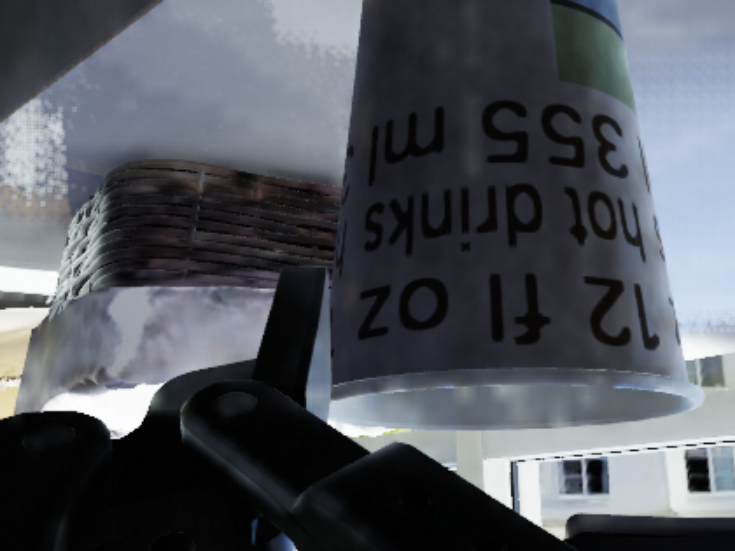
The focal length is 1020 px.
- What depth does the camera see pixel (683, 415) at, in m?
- 1.002 metres from the camera.
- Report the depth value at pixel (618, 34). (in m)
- Looks like 0.232 metres.
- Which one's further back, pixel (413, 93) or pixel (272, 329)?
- It's pixel (413, 93).
